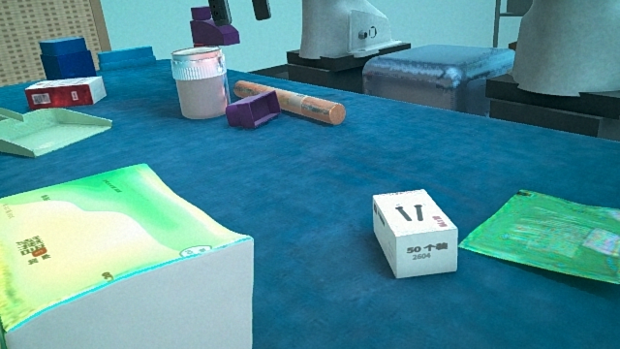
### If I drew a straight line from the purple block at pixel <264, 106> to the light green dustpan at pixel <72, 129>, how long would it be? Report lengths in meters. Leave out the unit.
0.269

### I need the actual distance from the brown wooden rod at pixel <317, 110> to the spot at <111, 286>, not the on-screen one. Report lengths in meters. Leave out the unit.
0.438

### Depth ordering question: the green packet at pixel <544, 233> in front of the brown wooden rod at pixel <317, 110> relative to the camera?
Yes

